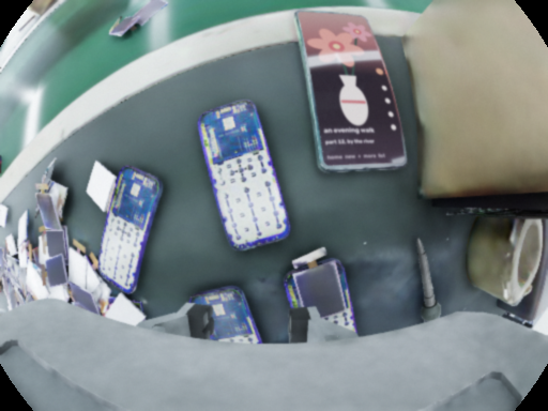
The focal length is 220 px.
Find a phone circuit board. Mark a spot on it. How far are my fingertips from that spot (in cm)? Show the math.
Where the fingertips would meet: at (250, 317), depth ≈ 11.0 cm
Phone circuit board: at (224, 142), depth ≈ 16.0 cm
Forward = object depth - fingertip depth = 16.0 - 11.0 = 5.0 cm
Right of the fingertips ≈ -2.5 cm
Down from the fingertips ≈ -11.0 cm
Distance = √(forward² + right² + down²) = √(5.0² + (-2.5)² + (-11.0)²) = 12.3 cm
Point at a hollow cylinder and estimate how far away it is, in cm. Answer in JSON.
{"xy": [502, 256], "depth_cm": 11.5}
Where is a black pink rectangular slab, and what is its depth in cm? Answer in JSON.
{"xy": [331, 58], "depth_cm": 15.7}
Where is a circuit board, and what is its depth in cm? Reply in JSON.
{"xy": [134, 206], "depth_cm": 16.0}
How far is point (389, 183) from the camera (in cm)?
16.8
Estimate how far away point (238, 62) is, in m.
0.168
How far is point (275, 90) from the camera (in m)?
0.168
